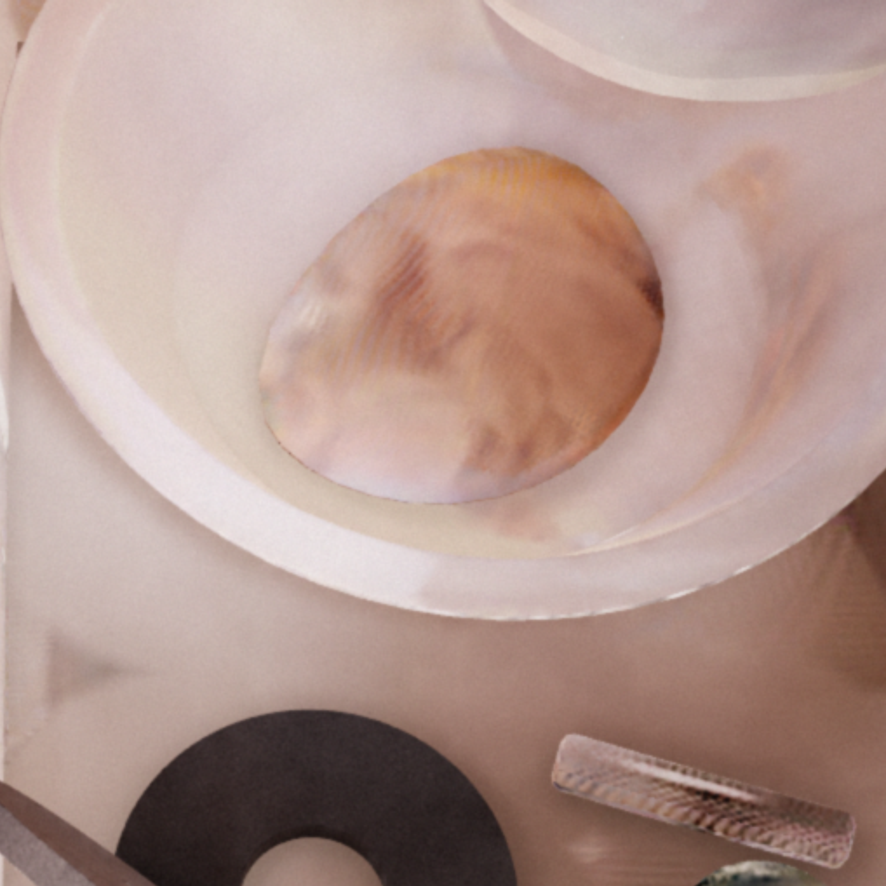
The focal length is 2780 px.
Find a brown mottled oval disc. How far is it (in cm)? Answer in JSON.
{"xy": [496, 277], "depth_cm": 110.8}
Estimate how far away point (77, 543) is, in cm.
108.9
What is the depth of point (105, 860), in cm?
95.4
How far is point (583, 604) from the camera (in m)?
0.940
